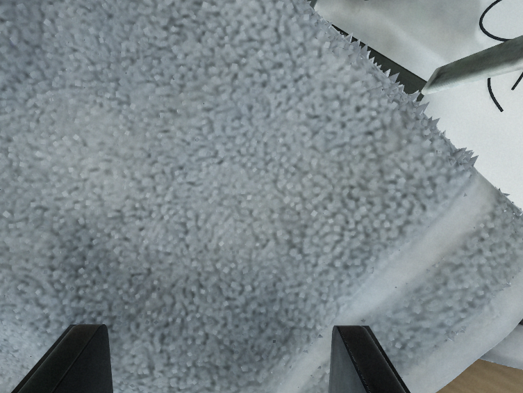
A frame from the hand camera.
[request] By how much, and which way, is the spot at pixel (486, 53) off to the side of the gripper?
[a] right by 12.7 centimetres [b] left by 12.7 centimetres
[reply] a
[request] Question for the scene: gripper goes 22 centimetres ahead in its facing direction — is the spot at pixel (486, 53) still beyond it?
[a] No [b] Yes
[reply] a
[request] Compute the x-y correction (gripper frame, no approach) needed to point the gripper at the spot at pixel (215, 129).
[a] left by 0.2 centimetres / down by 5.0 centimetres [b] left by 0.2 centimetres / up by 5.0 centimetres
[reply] b
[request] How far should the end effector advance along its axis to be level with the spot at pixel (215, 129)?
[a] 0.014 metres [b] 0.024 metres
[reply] b
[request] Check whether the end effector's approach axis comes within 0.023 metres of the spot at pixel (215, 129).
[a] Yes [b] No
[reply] b
